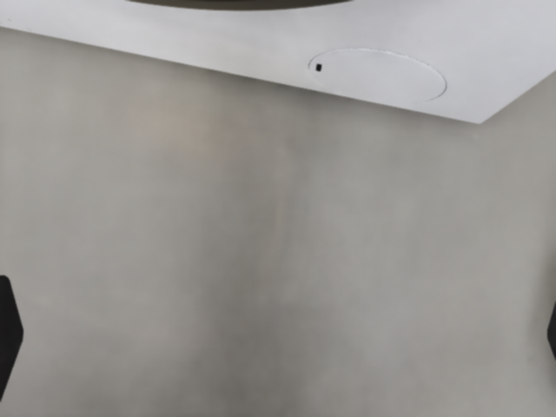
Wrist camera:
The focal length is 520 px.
Fingers up or down in cam image for point column 512, row 26	Up
Fingers up or down in cam image for point column 132, row 369	Down
forward TCP travel left to point column 512, row 26	9 in
sideways offset of point column 132, row 369 from fingertips	Left by 5 in
